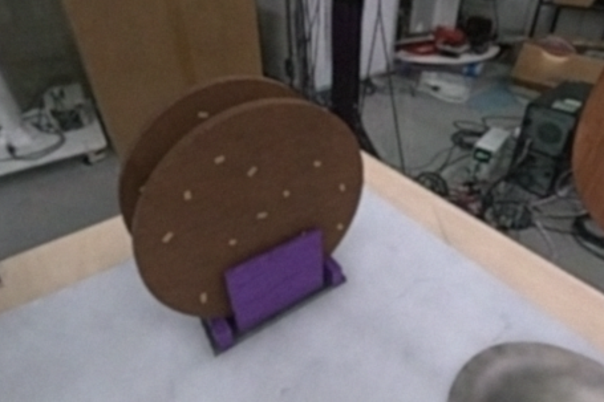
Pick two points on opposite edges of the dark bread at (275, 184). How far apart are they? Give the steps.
True span ≈ 16.2 cm
Edge pixels: (136, 265), (356, 139)
Span in the image = sqrt((356 - 136)^2 + (265 - 139)^2) = 254 px
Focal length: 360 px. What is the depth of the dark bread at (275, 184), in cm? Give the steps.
Distance from the camera = focal length * true span / span in the image = 360 * 16.2 / 254 = 23.0 cm
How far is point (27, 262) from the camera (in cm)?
37.5
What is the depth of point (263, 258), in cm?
25.5
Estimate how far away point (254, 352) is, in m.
0.269
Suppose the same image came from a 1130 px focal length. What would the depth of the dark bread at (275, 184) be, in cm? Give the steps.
Distance from the camera = focal length * true span / span in the image = 1130 * 16.2 / 254 = 72.1 cm
